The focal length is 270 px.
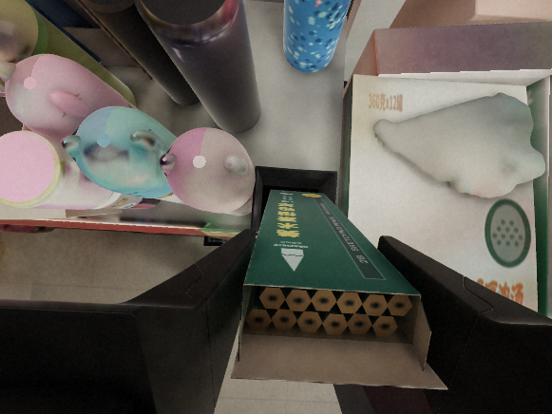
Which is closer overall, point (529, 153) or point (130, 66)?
point (529, 153)

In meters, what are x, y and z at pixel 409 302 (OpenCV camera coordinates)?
(0.038, 0.027, 0.077)

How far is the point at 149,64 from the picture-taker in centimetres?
24.9

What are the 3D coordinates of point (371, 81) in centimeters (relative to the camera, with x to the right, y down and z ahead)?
(10.3, -13.6, 28.9)

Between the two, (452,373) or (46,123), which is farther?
(46,123)

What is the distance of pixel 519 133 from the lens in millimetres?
257

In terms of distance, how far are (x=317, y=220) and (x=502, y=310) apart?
9.4 centimetres

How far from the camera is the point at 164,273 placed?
168.9 centimetres

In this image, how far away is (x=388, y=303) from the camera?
77 millimetres

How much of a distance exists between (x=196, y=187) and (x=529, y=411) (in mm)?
165

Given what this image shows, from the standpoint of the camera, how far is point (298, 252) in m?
0.10

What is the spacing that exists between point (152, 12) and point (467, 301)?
0.20 meters

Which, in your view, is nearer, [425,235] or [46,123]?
[46,123]

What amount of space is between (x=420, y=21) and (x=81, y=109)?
51.2 centimetres

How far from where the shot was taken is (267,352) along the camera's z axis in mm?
70

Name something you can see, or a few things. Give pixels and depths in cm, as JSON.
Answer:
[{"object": "dark cylindrical tumbler", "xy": [226, 85], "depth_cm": 22.0}, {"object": "pale crumpled cloth", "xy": [445, 138], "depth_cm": 26.6}, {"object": "green pencil box", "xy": [354, 336], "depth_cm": 7.9}]

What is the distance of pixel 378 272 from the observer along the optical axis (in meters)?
0.09

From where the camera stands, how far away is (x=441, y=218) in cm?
28.3
